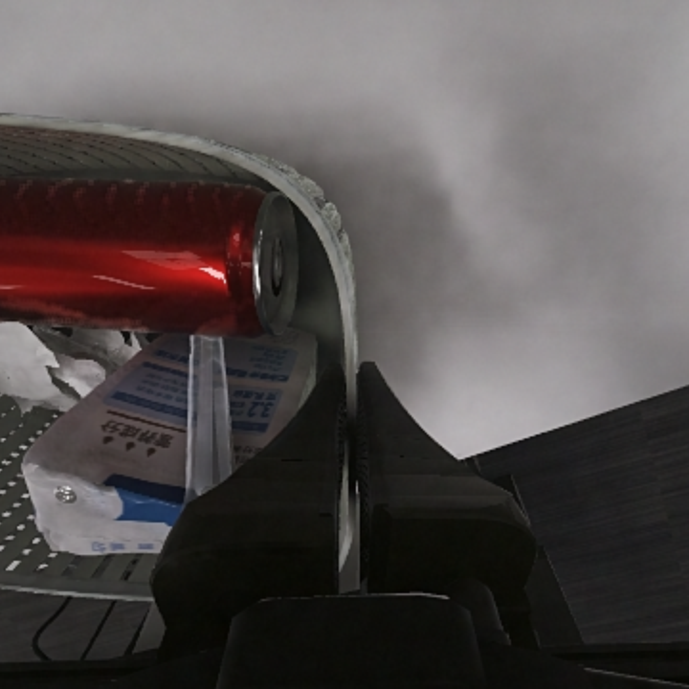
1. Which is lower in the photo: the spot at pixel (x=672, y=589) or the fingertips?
The spot at pixel (x=672, y=589).
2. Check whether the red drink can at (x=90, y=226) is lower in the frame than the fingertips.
No.
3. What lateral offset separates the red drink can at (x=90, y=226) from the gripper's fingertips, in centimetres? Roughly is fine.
8 cm left.
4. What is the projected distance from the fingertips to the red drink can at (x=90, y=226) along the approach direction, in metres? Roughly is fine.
About 0.03 m.
